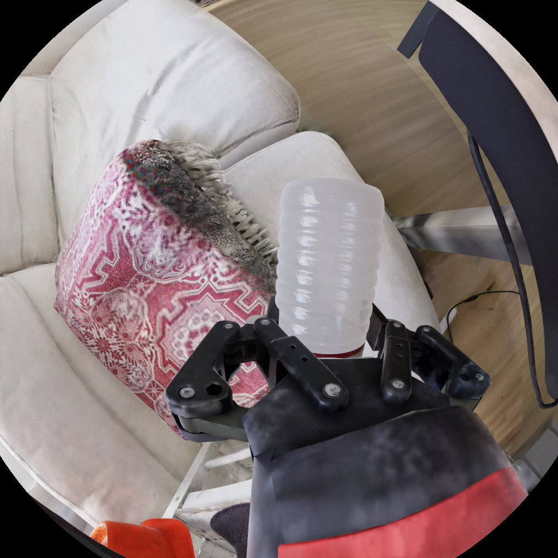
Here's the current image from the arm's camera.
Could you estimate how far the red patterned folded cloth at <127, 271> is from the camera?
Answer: 25.4 centimetres
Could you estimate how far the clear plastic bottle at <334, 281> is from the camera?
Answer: 11.4 centimetres
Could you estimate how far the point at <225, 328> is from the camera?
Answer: 10.9 centimetres
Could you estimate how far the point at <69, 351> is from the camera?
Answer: 30.7 centimetres
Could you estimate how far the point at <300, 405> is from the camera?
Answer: 6.8 centimetres
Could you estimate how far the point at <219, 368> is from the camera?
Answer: 9.1 centimetres
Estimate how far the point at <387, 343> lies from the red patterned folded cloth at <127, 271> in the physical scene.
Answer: 29.9 centimetres
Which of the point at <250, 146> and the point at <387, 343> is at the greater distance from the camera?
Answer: the point at <250, 146>
